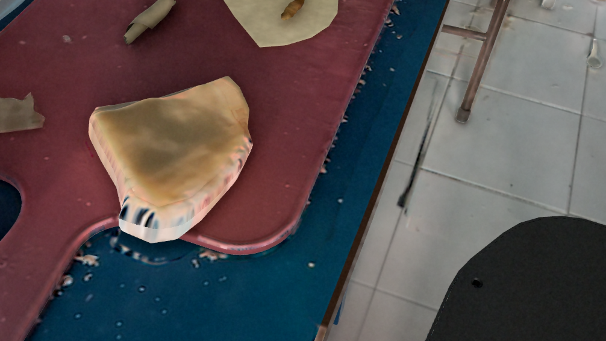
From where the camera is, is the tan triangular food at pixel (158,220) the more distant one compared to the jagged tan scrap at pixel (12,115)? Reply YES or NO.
NO.

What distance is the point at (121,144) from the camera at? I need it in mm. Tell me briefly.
About 276 mm.

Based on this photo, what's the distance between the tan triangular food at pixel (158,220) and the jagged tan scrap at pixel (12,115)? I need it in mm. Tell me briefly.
roughly 109 mm

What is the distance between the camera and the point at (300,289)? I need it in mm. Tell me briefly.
Close to 263 mm.

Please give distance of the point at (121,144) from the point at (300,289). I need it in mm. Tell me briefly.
Straight line: 99 mm.

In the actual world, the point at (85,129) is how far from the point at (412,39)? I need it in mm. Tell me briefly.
189 mm or so.

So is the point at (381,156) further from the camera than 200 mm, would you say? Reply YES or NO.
YES.

